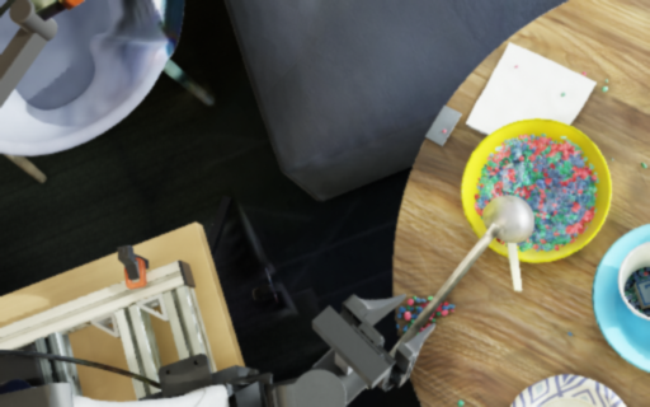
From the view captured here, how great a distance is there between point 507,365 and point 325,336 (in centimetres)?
29.1

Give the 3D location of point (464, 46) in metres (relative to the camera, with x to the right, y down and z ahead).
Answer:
(0.286, -0.322, 2.063)

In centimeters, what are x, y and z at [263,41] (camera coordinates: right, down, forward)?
(-13.4, -35.2, 218.2)

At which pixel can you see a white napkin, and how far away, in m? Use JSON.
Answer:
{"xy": [499, 107], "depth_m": 1.290}

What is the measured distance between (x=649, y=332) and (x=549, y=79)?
34.0cm

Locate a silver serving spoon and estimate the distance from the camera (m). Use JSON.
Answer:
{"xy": [514, 215], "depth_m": 1.177}

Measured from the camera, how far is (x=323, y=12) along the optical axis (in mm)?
2154

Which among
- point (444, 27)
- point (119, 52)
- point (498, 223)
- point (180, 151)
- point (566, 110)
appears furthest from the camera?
point (180, 151)

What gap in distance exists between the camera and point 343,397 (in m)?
1.019

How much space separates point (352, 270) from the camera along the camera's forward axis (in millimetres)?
2370

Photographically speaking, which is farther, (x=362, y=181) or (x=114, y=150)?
(x=114, y=150)

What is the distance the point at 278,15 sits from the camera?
2.183 metres

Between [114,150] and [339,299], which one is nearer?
[339,299]

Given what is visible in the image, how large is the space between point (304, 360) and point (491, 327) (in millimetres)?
1162

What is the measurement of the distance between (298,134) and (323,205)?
13.64 inches

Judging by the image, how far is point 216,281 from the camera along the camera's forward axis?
149.2cm

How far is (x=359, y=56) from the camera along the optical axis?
83.19 inches

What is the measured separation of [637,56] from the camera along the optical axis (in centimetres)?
126.8

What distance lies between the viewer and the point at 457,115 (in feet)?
4.276
